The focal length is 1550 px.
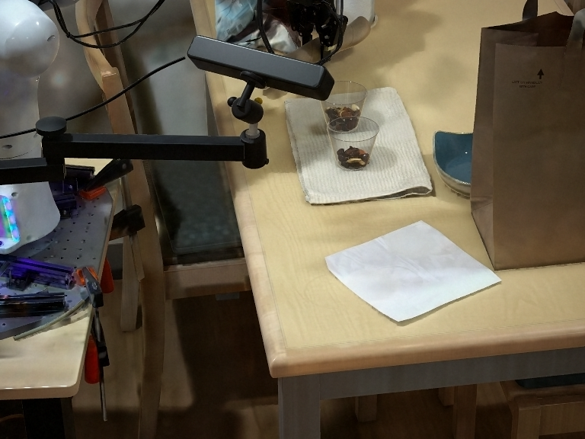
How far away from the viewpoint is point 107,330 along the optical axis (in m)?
3.573

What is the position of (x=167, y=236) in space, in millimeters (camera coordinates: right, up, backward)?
(-248, -34, -3081)

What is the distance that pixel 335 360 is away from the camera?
2.221 meters

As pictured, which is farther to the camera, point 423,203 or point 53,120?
point 423,203

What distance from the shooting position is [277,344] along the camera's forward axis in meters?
2.239

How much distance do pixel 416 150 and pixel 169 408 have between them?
962 millimetres

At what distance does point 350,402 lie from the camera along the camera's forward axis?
3.341 m

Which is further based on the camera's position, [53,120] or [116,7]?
[116,7]

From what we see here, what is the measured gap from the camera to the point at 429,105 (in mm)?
2843

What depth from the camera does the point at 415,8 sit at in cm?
320.0

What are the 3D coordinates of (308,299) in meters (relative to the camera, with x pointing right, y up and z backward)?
(0.025, -0.121, -2.331)

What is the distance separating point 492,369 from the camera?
2.311 metres

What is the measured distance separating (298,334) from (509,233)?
0.370 m

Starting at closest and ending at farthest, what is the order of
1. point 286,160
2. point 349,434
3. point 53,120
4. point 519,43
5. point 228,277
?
point 53,120 < point 519,43 < point 286,160 < point 228,277 < point 349,434

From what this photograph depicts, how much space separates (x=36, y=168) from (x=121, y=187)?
804 millimetres

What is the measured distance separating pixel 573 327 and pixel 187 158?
75.0cm

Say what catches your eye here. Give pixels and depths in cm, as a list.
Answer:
- clear plastic cup [350,140]: 267.0 cm
- white paper napkin [403,285]: 235.4 cm

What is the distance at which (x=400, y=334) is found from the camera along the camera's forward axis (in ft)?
7.393
